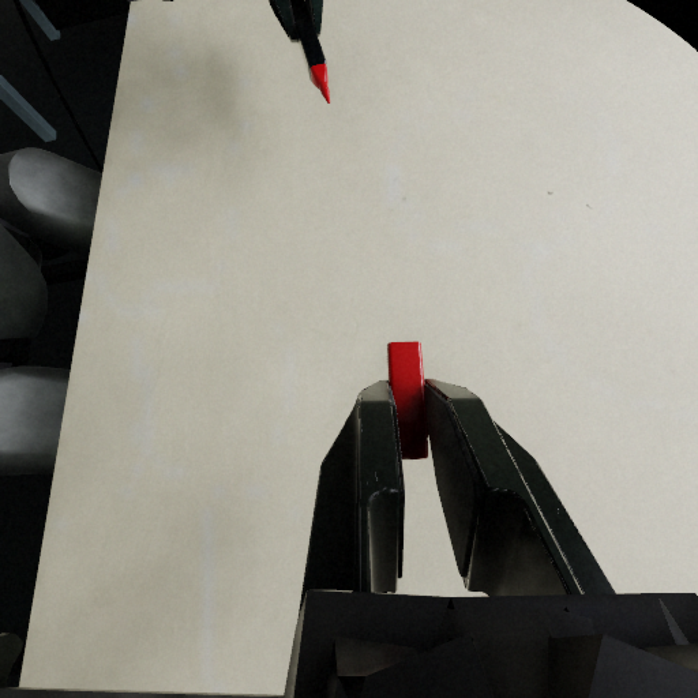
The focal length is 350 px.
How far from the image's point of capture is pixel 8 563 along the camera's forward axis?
917 mm

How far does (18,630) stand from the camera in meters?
0.87

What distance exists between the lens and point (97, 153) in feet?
4.42

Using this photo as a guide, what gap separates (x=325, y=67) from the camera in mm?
178

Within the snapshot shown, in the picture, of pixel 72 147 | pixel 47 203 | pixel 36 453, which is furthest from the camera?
pixel 72 147

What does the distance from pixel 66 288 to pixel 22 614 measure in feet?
3.04

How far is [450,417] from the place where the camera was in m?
0.07

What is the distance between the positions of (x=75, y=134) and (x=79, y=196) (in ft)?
4.85

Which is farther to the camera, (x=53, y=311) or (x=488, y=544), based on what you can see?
(x=53, y=311)

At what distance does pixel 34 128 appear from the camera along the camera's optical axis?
133.2 centimetres

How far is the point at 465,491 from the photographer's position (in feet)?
0.21

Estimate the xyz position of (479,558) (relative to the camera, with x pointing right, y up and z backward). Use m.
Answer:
(0.024, -0.039, -0.064)

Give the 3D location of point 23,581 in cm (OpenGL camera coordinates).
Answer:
(-84.1, -60.1, -90.1)

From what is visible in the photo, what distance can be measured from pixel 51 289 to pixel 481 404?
151.8 cm

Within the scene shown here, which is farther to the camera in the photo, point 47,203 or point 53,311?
point 53,311

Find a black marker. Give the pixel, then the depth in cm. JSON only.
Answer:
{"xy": [311, 47], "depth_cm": 18.1}

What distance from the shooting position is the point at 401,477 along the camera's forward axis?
60 mm

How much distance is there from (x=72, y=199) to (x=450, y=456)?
45.6 centimetres
